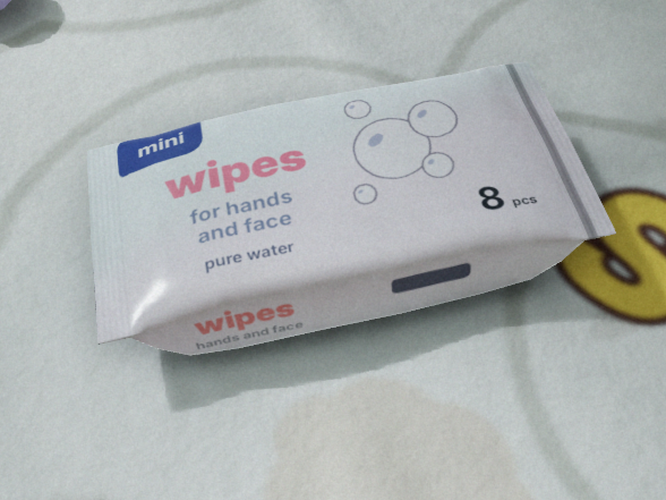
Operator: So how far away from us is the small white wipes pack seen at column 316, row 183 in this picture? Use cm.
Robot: Looks like 17.7 cm.
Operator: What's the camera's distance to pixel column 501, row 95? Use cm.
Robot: Close to 18.9 cm.
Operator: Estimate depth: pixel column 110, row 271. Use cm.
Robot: That's 17.3 cm.
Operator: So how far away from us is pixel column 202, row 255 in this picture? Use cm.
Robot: 16.9 cm from the camera.
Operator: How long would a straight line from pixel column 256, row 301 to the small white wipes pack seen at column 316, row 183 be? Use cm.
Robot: Estimated: 2.5 cm.
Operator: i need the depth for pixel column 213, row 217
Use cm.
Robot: Close to 17.4 cm.
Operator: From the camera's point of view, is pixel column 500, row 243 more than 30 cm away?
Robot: nope
